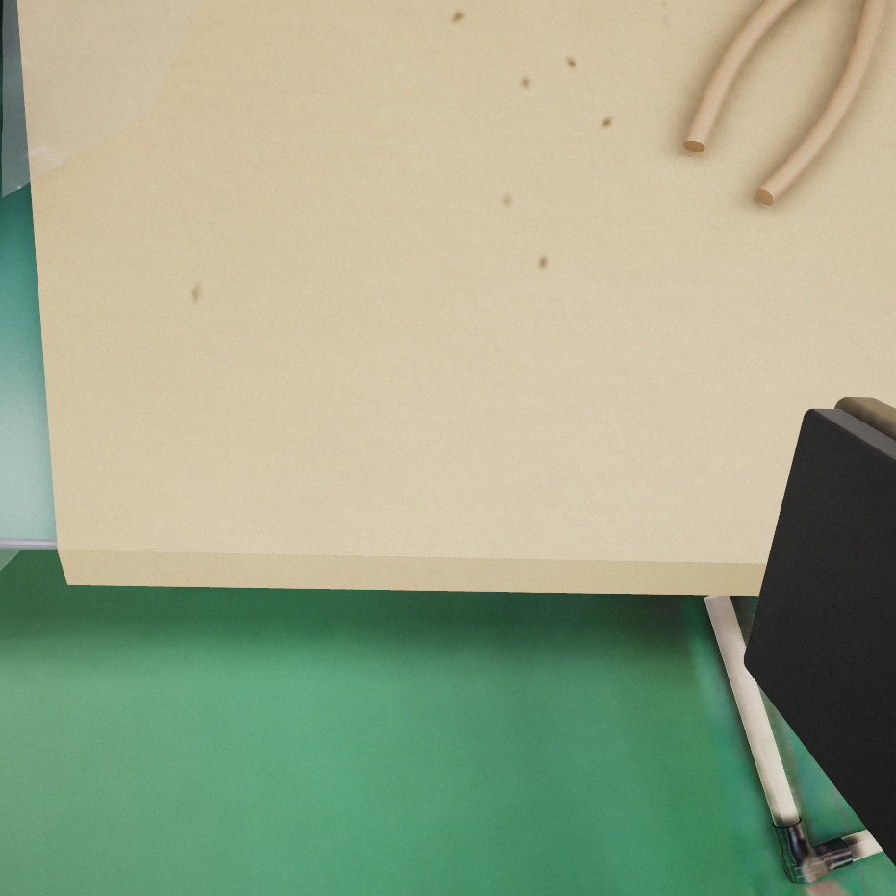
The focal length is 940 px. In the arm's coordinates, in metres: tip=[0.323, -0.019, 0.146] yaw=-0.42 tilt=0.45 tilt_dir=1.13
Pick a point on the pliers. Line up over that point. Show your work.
Pliers: pixel (818, 139)
Where the gripper would land: (318, 559)
Offset right in the image ≈ 0.156 m
Offset up in the image ≈ 0.136 m
Image right, in the arm's axes = (cos(yaw), sin(yaw)) = (cos(-0.42), sin(-0.42)) = (0.913, -0.408)
Image up, in the arm's axes = (-sin(yaw), cos(yaw)) = (0.408, 0.913)
Move = offset right × image right + offset up × image up = 0.156 × (0.913, -0.408) + 0.136 × (0.408, 0.913) = (0.198, 0.061) m
New position = tip + move = (0.323, -0.019) + (0.198, 0.061) = (0.521, 0.042) m
Length of the move = √(0.198² + 0.061²) = 0.207 m
Lined up before the move (within 0.02 m)? 0.207 ≥ 0.02, so no
